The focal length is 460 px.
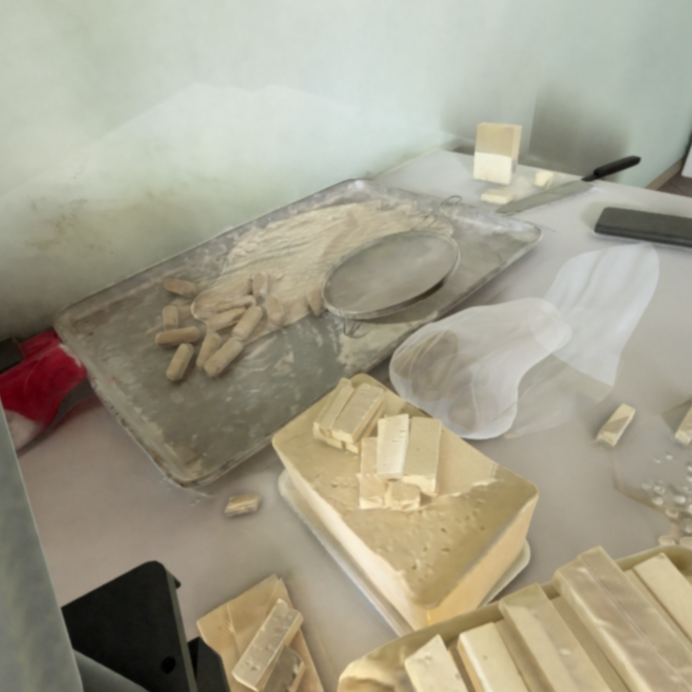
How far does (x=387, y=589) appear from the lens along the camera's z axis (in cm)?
29.9

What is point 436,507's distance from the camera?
296 mm

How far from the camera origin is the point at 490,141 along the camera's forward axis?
2.815ft

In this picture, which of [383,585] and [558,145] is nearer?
[383,585]

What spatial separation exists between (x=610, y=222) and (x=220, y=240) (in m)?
0.616

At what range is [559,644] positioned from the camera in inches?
6.39

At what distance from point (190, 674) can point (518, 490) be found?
23.5 centimetres

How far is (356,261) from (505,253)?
0.728 feet

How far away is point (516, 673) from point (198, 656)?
0.111 meters

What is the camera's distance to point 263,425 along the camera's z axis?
48.0cm

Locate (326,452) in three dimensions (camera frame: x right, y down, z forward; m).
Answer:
(-0.014, 0.080, 0.345)

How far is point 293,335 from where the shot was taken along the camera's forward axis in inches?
23.25

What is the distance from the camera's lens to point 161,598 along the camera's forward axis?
131 mm

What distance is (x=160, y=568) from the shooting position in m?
0.137

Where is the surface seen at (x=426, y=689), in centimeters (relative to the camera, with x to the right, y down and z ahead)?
(2.9, 12.5, 16.7)

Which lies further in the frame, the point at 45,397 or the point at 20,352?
the point at 20,352

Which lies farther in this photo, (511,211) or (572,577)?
(511,211)
